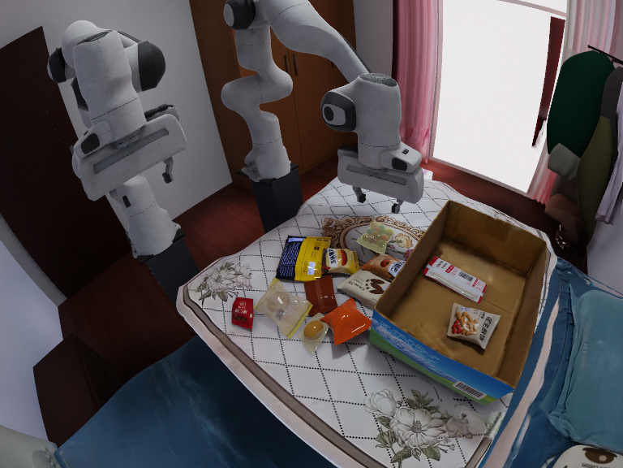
Could you check which is nearer to the camera, the yellow edged snack bag at (273, 303) or the large yellow black packet at (297, 252)? Tell me briefly.
Answer: The yellow edged snack bag is the nearer one.
Which one is more in the foreground, the orange snack bag at (343, 323) or the spot at pixel (549, 296)? Tell me briefly.
Answer: That would be the orange snack bag at (343, 323).
The blue cardboard box at (485, 378) or the red white flat snack packet at (470, 288), which one's closer? Tell me briefly.
Answer: The blue cardboard box is nearer.
Out of the spot at pixel (361, 72) and the spot at pixel (266, 366), which one is the farther away? Tell me briefly.
Answer: The spot at pixel (361, 72) lies farther out.
Which is closer to where the photo was taken from, the spot at pixel (225, 226) or the vacuum packed brown egg at (316, 335)? Tell me briefly.
Answer: I'd say the vacuum packed brown egg at (316, 335).
The spot at pixel (126, 344) is how far from the camera? Tell me briefly.
Answer: Somewhere near 55.8 in.
What's the camera's distance to the spot at pixel (483, 229)? Tell me briefly.
Answer: Estimated at 21.1 in.
What depth would a depth sensor at the camera report for the spot at pixel (259, 236)? Tell me briefly.
Answer: It's about 81.9 in away.
